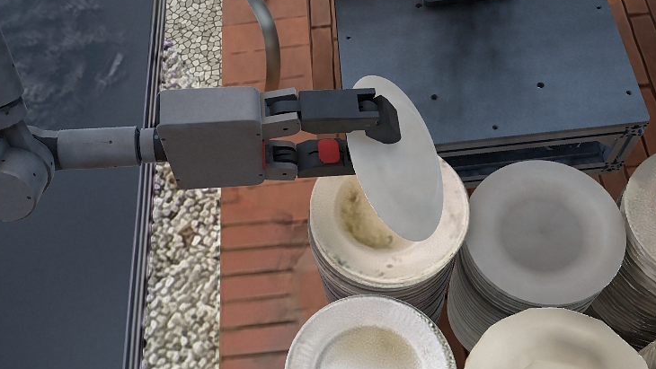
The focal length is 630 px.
- Please tell me the depth of the surface at (414,100) as seen from the camera. No need to be exact.
- About 44 inches
- Identify the one closer to the camera: the surface at (424,364) or the surface at (619,39).
- The surface at (424,364)
- Tell me the distance from the camera to the surface at (534,91). No need to be exact.
- About 43 inches
